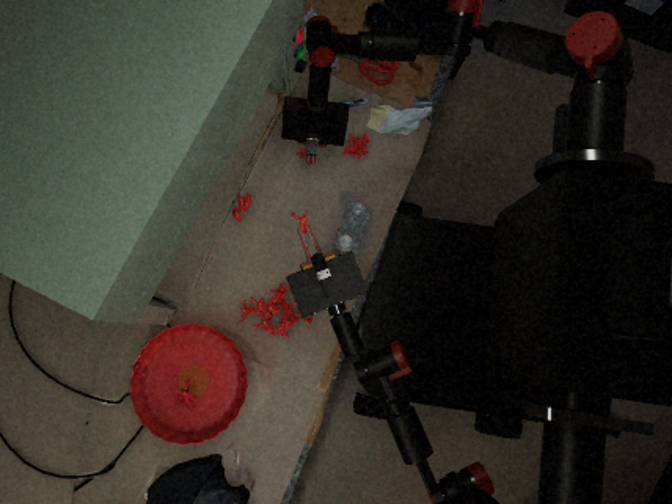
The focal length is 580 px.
I want to know how far the red round dish seen at 186,357 is from the spot at 44,485. Answer in m. Return JSON. Answer: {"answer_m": 0.40}
Where along the depth axis is the grey slab seen at 349,220, counting from the camera, in m? Return JSON. Answer: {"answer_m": 1.33}
Estimate how far from the lens the red round dish seen at 186,357 is. Answer in m. Return JSON. Answer: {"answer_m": 1.29}
What's the spatial distance between the grey slab seen at 349,220 and the spot at 197,192, in m? Return JSON. Answer: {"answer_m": 0.40}
Not the pixel distance, the real one: how far is the spot at 222,22 from the spot at 49,415, in m? Return JSON. Answer: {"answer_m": 0.92}
